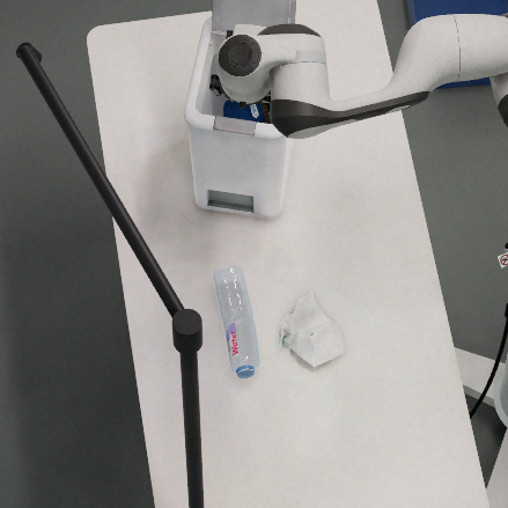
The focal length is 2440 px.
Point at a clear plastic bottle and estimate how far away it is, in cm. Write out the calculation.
Position in the image: (236, 344)
Edge pixels: (222, 322), (253, 315)
Apparent span = sqrt((253 - 222)^2 + (322 - 315)^2) = 32 px
True span ≈ 5.8 cm
Depth = focal length * true span / apparent span = 2440 * 5.8 / 32 = 442.2 cm
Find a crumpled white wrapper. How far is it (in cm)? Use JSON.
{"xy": [307, 317], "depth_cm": 453.5}
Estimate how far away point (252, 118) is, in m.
4.650
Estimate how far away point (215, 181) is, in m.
4.553
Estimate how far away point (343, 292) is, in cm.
457.3
